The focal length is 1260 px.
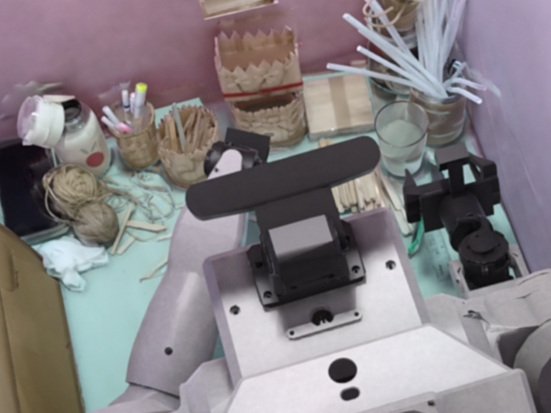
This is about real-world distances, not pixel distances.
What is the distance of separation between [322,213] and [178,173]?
916 millimetres

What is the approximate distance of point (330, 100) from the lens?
2.047 metres

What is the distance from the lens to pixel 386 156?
6.349 ft

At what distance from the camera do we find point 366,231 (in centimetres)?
116.2

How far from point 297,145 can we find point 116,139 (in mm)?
289

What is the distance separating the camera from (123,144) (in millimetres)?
1982

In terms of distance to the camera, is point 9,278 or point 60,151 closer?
point 9,278

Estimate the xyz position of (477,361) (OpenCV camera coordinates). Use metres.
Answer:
(0.162, 0.124, 1.009)

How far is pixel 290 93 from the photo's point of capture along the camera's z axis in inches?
79.97

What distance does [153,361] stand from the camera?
63.29 inches

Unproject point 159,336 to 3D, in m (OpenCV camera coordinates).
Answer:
(-0.148, 0.166, 1.616)

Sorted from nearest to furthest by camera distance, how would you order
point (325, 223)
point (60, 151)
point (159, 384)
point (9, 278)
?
point (325, 223) → point (159, 384) → point (9, 278) → point (60, 151)

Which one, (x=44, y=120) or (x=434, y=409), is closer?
(x=434, y=409)

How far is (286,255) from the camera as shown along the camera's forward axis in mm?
1080

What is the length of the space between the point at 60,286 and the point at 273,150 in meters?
0.400

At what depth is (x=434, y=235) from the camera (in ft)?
6.325

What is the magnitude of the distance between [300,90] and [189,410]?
87.2 cm
